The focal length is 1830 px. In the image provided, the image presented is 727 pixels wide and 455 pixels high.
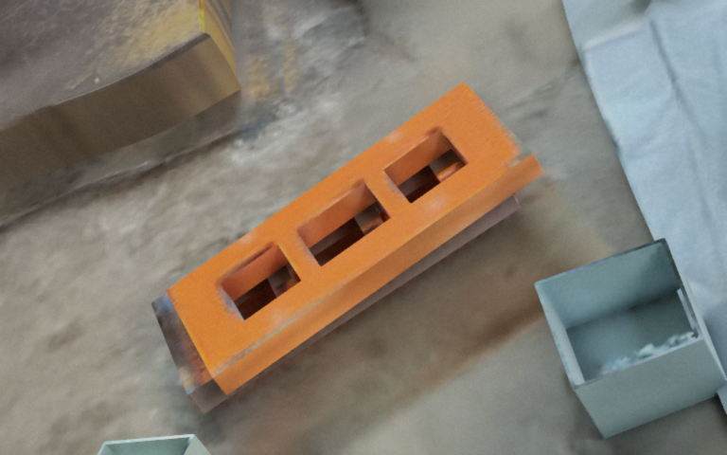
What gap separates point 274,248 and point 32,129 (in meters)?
0.274

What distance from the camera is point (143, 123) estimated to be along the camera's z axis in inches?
43.19

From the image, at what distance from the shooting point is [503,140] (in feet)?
2.837

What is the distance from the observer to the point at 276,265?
35.35 inches

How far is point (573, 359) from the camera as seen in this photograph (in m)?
0.787

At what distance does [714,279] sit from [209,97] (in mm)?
401

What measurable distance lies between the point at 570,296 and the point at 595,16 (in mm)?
218

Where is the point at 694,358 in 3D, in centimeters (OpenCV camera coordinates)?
(13.3, 5.3, 73.8)

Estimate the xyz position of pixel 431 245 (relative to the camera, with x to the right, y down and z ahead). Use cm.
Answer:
(3.2, 0.8, 85.2)

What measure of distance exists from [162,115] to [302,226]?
230 millimetres

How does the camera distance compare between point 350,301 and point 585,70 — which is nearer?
point 350,301

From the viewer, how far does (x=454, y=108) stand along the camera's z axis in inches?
35.46

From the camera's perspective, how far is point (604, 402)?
0.751 m

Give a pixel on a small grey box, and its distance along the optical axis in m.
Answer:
(644,340), 0.790 m

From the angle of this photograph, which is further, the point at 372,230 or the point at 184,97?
the point at 184,97

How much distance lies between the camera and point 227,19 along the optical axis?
114.6 cm

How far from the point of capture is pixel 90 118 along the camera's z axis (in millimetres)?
1096

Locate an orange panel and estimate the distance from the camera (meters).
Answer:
(457, 121), 0.892 meters

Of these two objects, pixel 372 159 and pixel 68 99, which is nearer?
pixel 372 159
